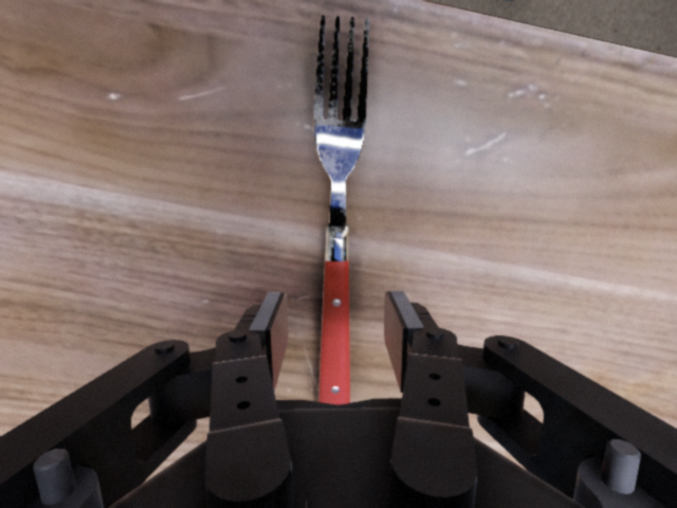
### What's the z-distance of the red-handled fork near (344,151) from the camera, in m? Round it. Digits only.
0.19

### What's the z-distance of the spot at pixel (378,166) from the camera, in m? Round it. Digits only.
0.19

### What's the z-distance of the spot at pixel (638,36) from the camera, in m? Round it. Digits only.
0.98

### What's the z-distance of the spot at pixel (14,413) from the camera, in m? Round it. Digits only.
0.22

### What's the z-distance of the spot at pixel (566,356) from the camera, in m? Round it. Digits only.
0.22

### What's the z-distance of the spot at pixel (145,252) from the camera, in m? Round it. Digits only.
0.20

